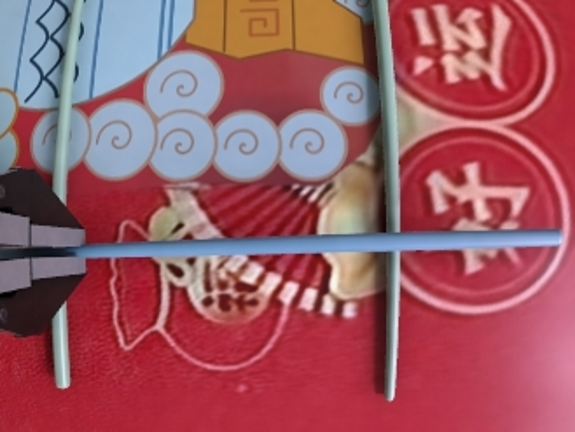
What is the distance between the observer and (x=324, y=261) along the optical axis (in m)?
0.169

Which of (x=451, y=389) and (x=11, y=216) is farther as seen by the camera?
(x=451, y=389)

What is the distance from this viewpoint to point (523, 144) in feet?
0.566

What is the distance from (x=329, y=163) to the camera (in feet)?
0.566

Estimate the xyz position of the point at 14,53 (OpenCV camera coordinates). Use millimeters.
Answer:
(-125, -78, 179)

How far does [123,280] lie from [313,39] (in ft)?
0.400

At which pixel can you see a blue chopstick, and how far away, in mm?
[240,245], 144 mm

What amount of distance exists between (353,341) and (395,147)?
7.4 cm

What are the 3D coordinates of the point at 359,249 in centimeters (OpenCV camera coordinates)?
(2.3, 1.0, 14.3)

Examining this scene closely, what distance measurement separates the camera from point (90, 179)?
17.3 centimetres

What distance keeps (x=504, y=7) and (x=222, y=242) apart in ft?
0.526

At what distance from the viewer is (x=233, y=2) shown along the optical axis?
7.03 inches

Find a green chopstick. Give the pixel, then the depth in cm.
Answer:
(392, 216), 16.5 cm

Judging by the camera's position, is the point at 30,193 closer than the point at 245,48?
Yes

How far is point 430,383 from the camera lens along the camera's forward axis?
0.541 feet

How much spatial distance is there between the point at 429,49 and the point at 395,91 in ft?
0.083

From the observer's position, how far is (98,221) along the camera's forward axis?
171 millimetres

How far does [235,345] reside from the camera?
6.57 inches
